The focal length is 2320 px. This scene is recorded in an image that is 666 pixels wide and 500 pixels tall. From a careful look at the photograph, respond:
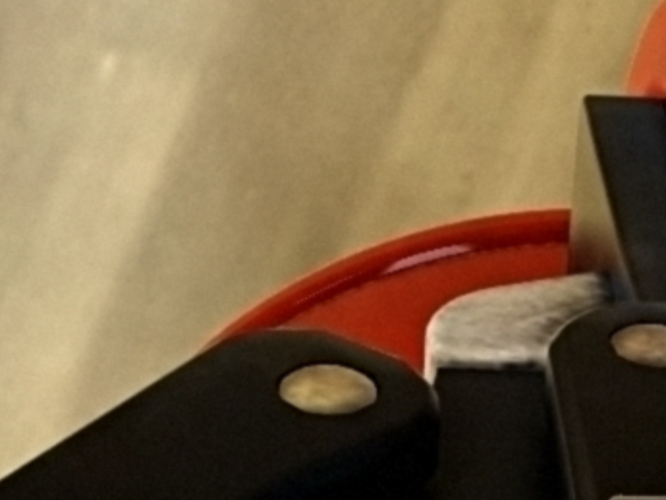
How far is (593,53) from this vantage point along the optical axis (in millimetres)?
310

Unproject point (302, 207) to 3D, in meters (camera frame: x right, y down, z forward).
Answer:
(-0.004, -0.006, 0.319)

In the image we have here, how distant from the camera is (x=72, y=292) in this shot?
1.066ft

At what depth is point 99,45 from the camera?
30.9 centimetres

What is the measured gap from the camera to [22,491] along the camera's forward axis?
0.112 meters

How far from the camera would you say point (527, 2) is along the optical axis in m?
0.307

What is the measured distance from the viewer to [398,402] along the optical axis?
0.121 metres

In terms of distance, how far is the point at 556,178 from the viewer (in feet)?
1.043

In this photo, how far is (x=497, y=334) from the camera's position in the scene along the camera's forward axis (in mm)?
140

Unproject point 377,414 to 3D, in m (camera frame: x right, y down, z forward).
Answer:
(0.002, 0.009, 0.120)

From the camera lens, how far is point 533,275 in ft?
0.708
